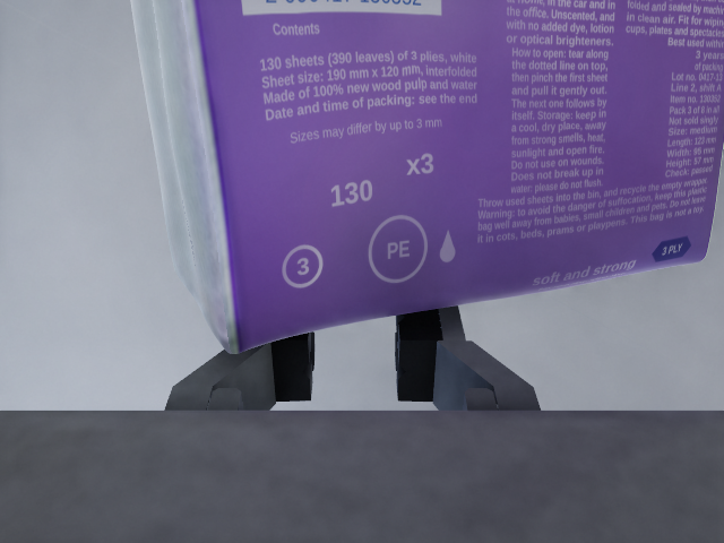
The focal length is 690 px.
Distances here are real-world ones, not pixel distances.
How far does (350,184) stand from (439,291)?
32mm

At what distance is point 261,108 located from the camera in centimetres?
11.8

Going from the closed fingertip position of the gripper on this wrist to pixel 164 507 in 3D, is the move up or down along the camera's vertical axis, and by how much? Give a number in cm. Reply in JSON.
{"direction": "down", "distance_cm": 2.2}

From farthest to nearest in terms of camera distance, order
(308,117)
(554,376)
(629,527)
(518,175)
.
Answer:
(554,376), (518,175), (308,117), (629,527)

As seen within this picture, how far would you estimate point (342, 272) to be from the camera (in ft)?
0.440

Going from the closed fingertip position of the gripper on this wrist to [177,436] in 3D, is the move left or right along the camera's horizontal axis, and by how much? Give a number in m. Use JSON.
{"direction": "left", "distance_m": 0.028}

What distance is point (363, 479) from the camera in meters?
0.106

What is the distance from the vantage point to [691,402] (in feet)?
0.829

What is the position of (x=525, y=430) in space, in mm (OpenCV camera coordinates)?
(27, 26, 114)

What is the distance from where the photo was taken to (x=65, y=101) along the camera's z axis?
29.3 centimetres

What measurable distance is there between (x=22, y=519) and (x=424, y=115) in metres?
0.093

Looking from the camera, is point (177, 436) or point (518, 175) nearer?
point (177, 436)

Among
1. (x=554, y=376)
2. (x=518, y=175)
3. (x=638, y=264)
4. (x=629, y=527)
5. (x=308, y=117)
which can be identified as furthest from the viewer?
(x=554, y=376)

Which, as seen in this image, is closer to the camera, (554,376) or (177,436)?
(177,436)

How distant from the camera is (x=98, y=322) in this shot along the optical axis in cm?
32.0

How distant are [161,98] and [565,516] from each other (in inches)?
4.37

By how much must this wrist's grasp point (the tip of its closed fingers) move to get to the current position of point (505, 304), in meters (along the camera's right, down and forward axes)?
(0.056, 0.000, 0.091)

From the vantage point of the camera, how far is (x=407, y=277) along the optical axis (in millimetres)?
140

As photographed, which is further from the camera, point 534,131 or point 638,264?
point 638,264

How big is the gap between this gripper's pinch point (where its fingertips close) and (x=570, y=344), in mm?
120

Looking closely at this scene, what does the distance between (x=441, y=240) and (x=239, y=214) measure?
0.042 meters

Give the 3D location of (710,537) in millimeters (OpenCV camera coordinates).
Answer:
(49, 37, 97)

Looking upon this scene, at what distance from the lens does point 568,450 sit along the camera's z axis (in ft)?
0.362

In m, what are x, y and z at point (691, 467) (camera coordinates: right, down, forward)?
(0.051, 0.030, 0.108)

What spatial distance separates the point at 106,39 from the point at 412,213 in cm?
20.2

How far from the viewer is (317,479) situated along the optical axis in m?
0.106
